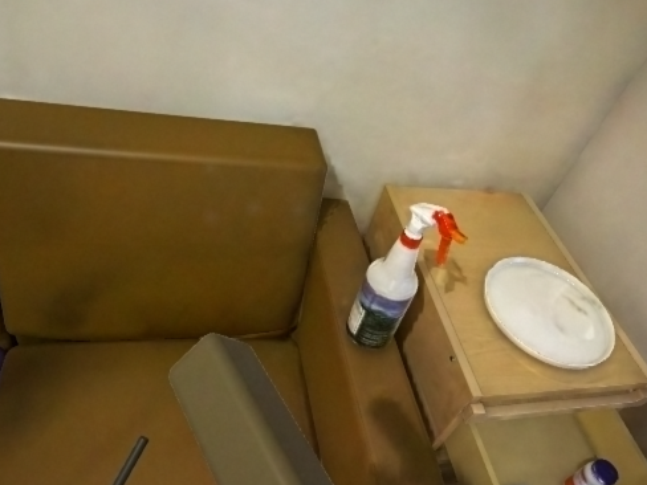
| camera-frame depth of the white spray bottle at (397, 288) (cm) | 79.4 |
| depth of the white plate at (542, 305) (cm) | 101.0 |
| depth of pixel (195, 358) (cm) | 21.3 |
